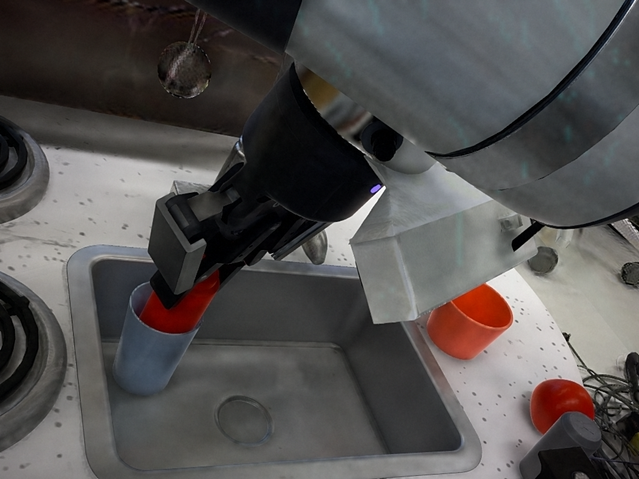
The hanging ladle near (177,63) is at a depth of twenty-one inches.
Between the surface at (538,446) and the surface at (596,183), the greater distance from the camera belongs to the surface at (538,446).
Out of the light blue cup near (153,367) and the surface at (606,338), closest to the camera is the light blue cup near (153,367).
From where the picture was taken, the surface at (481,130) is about seven inches away.
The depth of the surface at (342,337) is twenty-three inches.
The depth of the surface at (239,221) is fourteen inches.
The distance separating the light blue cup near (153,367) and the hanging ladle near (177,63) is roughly nine inches.
